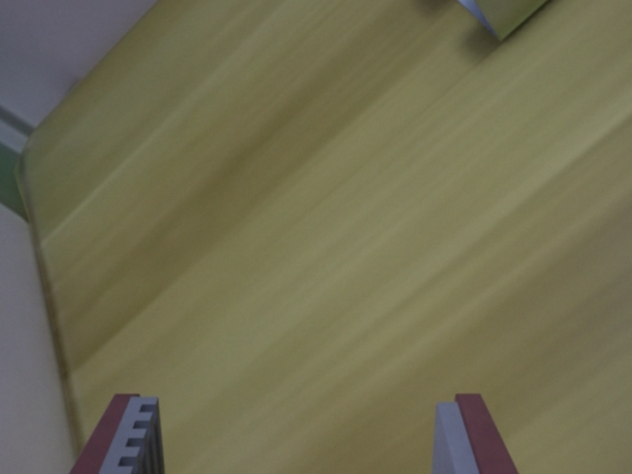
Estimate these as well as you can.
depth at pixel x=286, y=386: 268 millimeters
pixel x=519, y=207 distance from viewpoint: 242 millimeters
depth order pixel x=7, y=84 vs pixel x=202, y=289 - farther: pixel x=7, y=84
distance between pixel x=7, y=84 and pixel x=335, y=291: 276 millimeters
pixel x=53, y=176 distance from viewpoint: 413 millimeters
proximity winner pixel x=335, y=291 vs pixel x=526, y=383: pixel x=526, y=383
